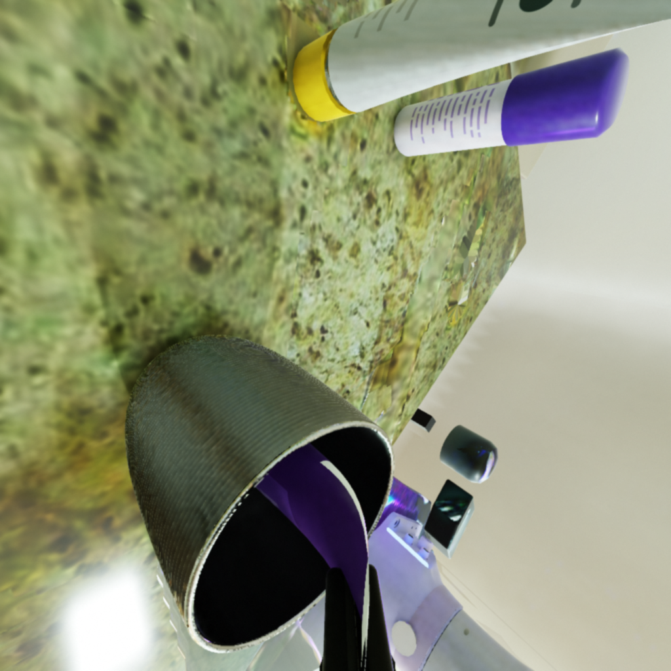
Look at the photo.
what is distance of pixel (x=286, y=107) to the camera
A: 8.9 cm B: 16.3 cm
B
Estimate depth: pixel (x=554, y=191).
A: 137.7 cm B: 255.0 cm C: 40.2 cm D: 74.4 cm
A
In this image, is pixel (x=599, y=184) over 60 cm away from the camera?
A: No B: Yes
B
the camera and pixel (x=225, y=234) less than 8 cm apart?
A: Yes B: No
B
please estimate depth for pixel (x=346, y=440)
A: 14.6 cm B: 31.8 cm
A
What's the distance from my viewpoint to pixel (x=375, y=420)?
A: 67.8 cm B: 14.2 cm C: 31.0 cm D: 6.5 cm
C
